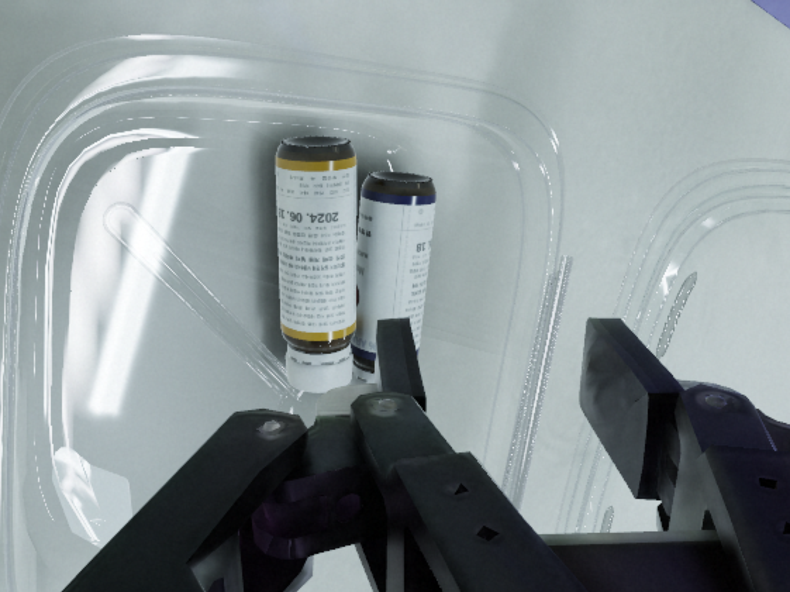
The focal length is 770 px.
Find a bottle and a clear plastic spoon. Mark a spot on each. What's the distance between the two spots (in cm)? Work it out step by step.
Bottle: at (307, 226), depth ≈ 22.5 cm
Clear plastic spoon: at (214, 319), depth ≈ 24.2 cm
Difference across the image ≈ 4.1 cm
Depth difference = 24.2 - 22.5 = 1.7 cm
Total distance = √(difference across the image² + depth difference²) = √(4.1² + 1.7²) = 4.4 cm
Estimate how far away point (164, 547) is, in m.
0.092
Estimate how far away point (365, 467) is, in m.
0.119
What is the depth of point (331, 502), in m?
0.118
